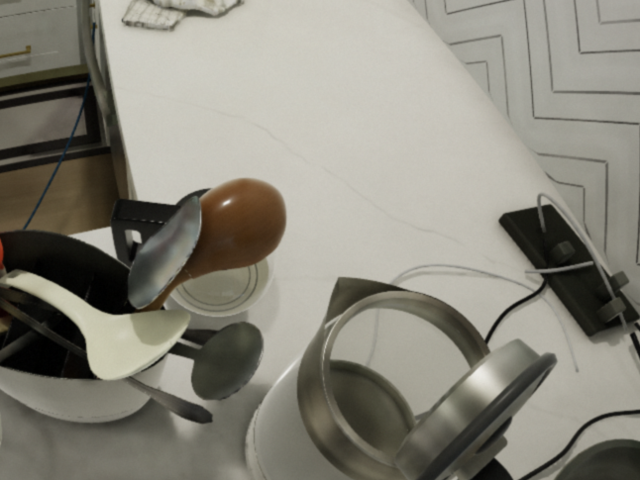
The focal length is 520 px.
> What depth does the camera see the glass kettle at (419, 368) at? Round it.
~43 cm
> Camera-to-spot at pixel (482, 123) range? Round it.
~86 cm
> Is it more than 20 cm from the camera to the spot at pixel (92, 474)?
yes
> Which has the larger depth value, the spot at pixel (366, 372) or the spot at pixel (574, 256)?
the spot at pixel (574, 256)
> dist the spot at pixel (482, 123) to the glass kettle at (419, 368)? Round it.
~56 cm
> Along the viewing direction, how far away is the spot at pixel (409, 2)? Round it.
~105 cm
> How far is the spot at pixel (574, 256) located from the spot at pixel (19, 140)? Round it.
~183 cm
